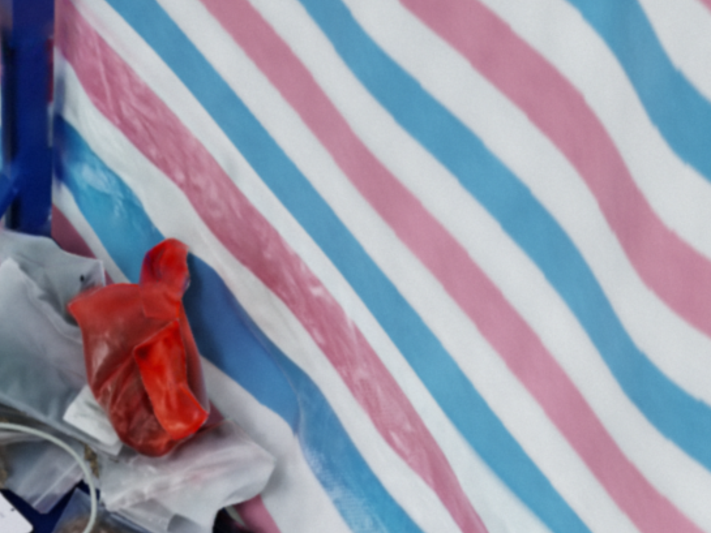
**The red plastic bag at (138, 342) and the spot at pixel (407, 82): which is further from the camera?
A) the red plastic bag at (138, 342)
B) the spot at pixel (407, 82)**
A)

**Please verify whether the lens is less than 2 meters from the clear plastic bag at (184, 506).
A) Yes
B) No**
B)

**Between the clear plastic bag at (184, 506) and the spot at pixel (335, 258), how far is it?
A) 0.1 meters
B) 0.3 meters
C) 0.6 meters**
B)

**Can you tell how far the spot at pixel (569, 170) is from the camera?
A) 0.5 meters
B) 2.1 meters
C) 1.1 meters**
B)

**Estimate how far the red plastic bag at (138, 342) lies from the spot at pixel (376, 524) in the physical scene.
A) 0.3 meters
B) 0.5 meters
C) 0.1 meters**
A)

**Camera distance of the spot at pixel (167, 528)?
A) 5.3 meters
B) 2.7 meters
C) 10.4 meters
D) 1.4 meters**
B)

